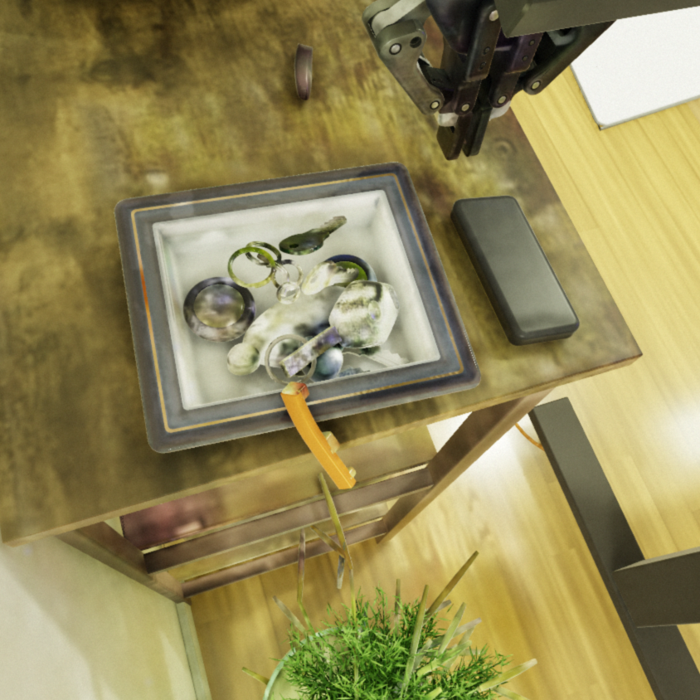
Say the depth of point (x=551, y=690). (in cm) 99.0cm.
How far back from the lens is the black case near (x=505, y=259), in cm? 37.6cm.
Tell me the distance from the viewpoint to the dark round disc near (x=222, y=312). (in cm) 34.1cm.
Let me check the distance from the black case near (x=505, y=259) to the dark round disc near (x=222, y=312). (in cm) 16.1cm.
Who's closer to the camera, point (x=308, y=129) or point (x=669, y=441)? Point (x=308, y=129).
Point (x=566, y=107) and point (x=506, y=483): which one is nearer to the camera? Point (x=506, y=483).
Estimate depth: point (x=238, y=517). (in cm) 63.6cm.
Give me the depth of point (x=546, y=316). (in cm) 36.3cm.
